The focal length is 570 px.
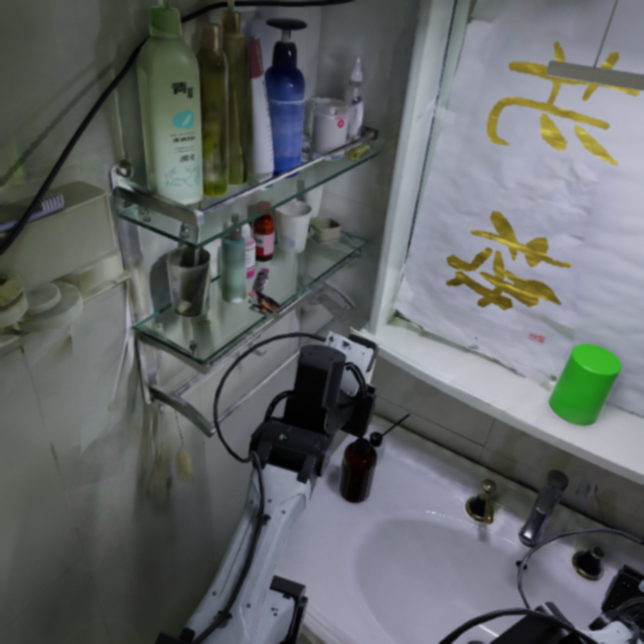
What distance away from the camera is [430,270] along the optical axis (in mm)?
1080

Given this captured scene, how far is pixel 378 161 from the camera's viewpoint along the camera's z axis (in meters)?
1.047

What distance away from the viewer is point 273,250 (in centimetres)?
102.8

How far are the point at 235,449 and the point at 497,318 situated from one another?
0.658 metres

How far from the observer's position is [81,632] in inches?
41.24

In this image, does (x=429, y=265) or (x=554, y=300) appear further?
(x=429, y=265)

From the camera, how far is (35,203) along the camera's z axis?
0.579 metres

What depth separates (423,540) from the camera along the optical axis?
1.216 m

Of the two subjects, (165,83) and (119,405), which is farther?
(119,405)

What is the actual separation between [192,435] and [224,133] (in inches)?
24.16

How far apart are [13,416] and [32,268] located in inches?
9.19

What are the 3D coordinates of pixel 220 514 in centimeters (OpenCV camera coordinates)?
(-24.4, 46.6, 137.9)

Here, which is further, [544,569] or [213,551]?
[213,551]

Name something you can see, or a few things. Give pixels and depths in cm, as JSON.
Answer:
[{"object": "chrome towel rail", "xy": [175, 401], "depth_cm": 91.7}, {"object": "light green shampoo bottle", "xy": [175, 83], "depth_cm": 67.4}, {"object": "glass shelf", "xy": [313, 264], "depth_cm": 104.0}, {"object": "brown glass refill bottle", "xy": [357, 483], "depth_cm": 116.3}]

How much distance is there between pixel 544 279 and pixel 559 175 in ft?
0.582

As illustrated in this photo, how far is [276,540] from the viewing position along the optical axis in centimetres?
55.5

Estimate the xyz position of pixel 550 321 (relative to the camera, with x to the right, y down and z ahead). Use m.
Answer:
(0.400, -0.001, 0.998)

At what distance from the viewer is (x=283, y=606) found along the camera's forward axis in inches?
28.59
